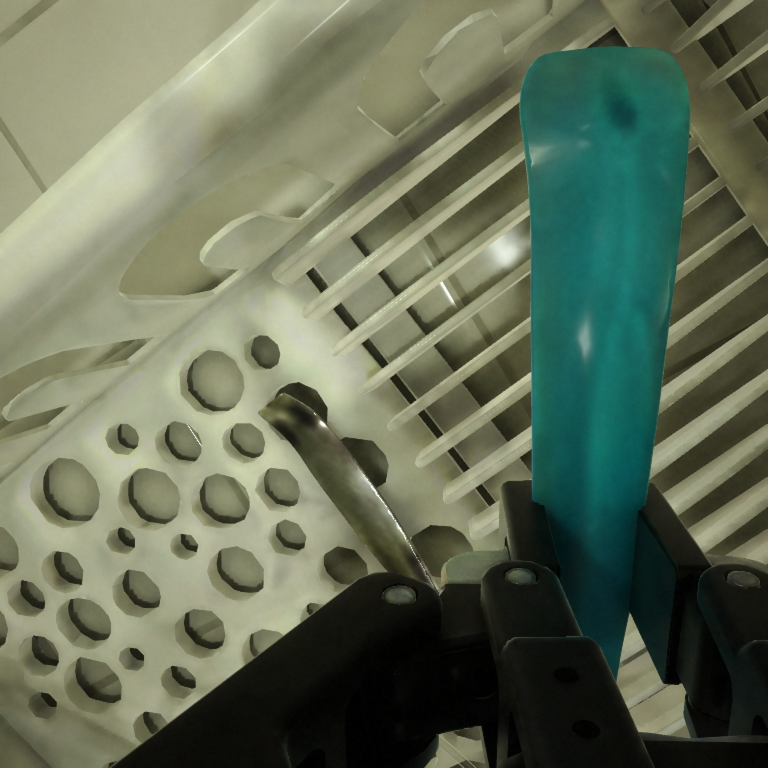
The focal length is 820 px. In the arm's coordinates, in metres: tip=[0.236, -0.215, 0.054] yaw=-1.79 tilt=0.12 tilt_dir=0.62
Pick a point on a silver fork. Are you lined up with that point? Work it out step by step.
Silver fork: pixel (323, 450)
Where the gripper would land: (546, 392)
Gap right in the picture ≈ -0.076 m
Gap up in the picture ≈ -0.018 m
Picture right, in the arm's axes = (cos(yaw), sin(yaw)) = (cos(-1.79), sin(-1.79)) = (-0.217, -0.976)
Picture up, in the arm's axes = (-sin(yaw), cos(yaw)) = (0.976, -0.217)
Move = gap right · picture right + gap up · picture up = -0.076 · (-0.217, -0.976) + (-0.018) · (0.976, -0.217) = (-0.001, 0.078) m
Target = tip + move = (0.236, -0.215) + (-0.001, 0.078) = (0.235, -0.137) m
Distance to move = √((-0.001)² + 0.078²) = 0.078 m
Lined up (within 0.02 m)? 0.078 ≥ 0.02, so no
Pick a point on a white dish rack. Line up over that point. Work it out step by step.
White dish rack: pixel (185, 136)
Where the gripper would land: (546, 392)
Gap right in the picture ≈ -0.083 m
Gap up in the picture ≈ 0.079 m
Picture right, in the arm's axes = (cos(yaw), sin(yaw)) = (cos(-1.79), sin(-1.79)) = (-0.217, -0.976)
Picture up, in the arm's axes = (-sin(yaw), cos(yaw)) = (0.976, -0.217)
Move = gap right · picture right + gap up · picture up = -0.083 · (-0.217, -0.976) + 0.079 · (0.976, -0.217) = (0.095, 0.064) m
Target = tip + move = (0.236, -0.215) + (0.095, 0.064) = (0.331, -0.151) m
Distance to move = √(0.095² + 0.064²) = 0.115 m
Lined up before moving (within 0.02 m)? 0.115 ≥ 0.02, so no
